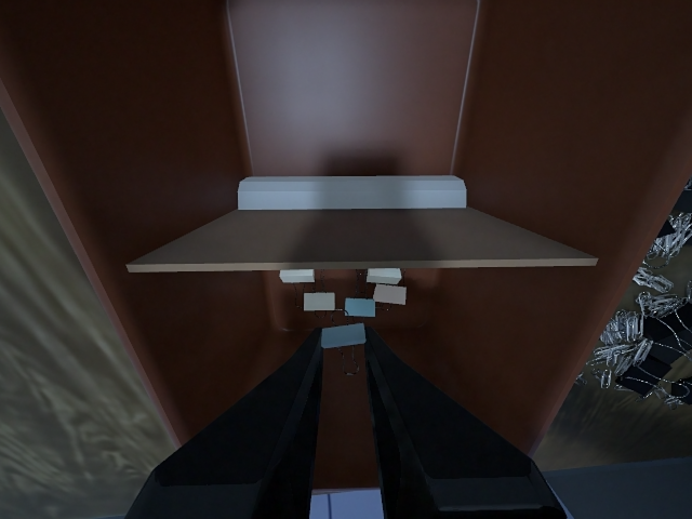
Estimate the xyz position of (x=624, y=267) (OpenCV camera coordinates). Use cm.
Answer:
(7.0, 0.2, 6.1)

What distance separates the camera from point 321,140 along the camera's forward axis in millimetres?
124

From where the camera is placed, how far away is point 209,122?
97 mm

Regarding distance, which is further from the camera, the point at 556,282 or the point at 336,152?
the point at 336,152

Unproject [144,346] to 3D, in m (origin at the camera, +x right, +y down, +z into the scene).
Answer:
(-0.057, 0.025, 0.070)

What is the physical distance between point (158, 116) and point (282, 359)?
0.444ft

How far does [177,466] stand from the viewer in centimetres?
4.0

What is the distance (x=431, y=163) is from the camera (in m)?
0.130

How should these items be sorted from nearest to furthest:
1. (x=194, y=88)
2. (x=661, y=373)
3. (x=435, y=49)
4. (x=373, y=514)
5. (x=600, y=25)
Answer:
(x=600, y=25) → (x=194, y=88) → (x=435, y=49) → (x=661, y=373) → (x=373, y=514)

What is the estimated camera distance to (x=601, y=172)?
2.54 inches

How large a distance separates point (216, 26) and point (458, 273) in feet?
0.519

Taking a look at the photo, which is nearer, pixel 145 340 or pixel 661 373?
pixel 145 340

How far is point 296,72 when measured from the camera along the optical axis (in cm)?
11.2

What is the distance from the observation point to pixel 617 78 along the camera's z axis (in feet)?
0.197

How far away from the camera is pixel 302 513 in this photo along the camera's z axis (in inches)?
2.84

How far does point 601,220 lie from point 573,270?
0.016 meters

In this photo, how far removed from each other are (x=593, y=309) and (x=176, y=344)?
12.7cm
